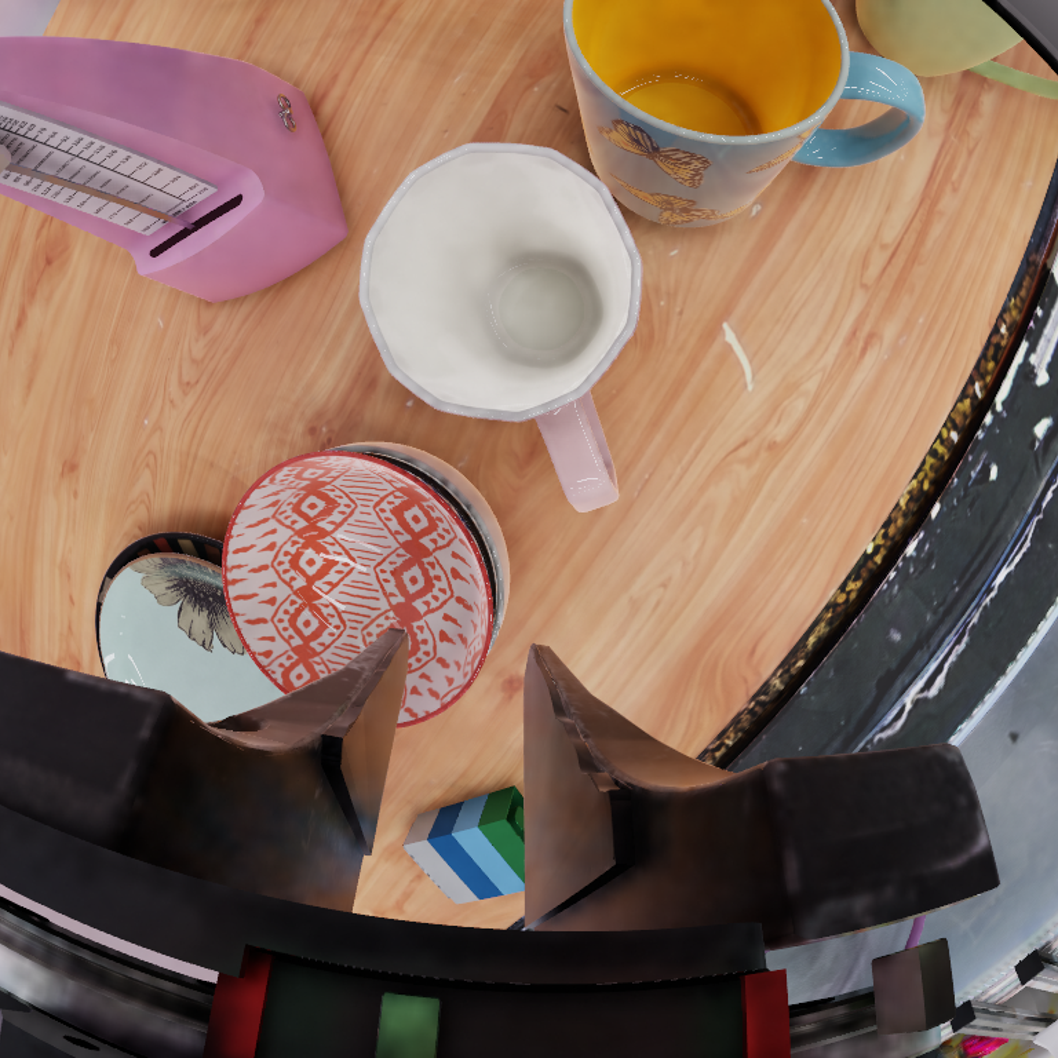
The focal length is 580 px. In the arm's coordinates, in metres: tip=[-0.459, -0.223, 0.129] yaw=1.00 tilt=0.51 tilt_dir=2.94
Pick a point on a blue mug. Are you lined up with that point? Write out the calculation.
Blue mug: at (649, 112)
Spot straight below the gripper: (546, 494)
Gap right in the image ≈ 0.034 m
Gap up in the image ≈ 0.189 m
Image right, in the arm's axes = (cos(yaw), sin(yaw)) = (cos(1.00), sin(1.00)) = (0.540, 0.841)
Image up, in the arm's axes = (-sin(yaw), cos(yaw)) = (-0.841, 0.540)
Move = gap right * image right + gap up * image up = 0.034 * (0.540, 0.841) + 0.189 * (-0.841, 0.540) = (-0.141, 0.131) m
Goal = tip + move = (-0.459, -0.223) + (-0.141, 0.131) = (-0.600, -0.092) m
Distance to move = sqrt((-0.141)^2 + 0.131^2) = 0.192 m
Lined up (within 0.02 m)? 0.192 >= 0.02, so no
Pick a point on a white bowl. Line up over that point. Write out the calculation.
White bowl: at (503, 566)
Spot straight below the gripper: (546, 494)
Gap right in the image ≈ -0.008 m
Gap up in the image ≈ -0.017 m
Image right, in the arm's axes = (cos(yaw), sin(yaw)) = (cos(1.00), sin(1.00)) = (0.540, 0.841)
Image up, in the arm's axes = (-sin(yaw), cos(yaw)) = (-0.841, 0.540)
Move = gap right * image right + gap up * image up = -0.008 * (0.540, 0.841) + (-0.017) * (-0.841, 0.540) = (0.010, -0.016) m
Goal = tip + move = (-0.459, -0.223) + (0.010, -0.016) = (-0.449, -0.239) m
Distance to move = sqrt(0.010^2 + (-0.016)^2) = 0.019 m
Lined up before the move (within 0.02 m)? 0.019 < 0.02, so yes
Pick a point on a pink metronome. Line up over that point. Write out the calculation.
Pink metronome: at (15, 113)
Spot straight below the gripper: (546, 494)
Gap right in the image ≈ -0.153 m
Gap up in the image ≈ 0.145 m
Image right, in the arm's axes = (cos(yaw), sin(yaw)) = (cos(1.00), sin(1.00)) = (0.540, 0.841)
Image up, in the arm's axes = (-sin(yaw), cos(yaw)) = (-0.841, 0.540)
Move = gap right * image right + gap up * image up = -0.153 * (0.540, 0.841) + 0.145 * (-0.841, 0.540) = (-0.205, -0.050) m
Goal = tip + move = (-0.459, -0.223) + (-0.205, -0.050) = (-0.664, -0.273) m
Distance to move = sqrt((-0.205)^2 + (-0.050)^2) = 0.211 m
Lined up before the move (within 0.02 m)? 0.211 >= 0.02, so no
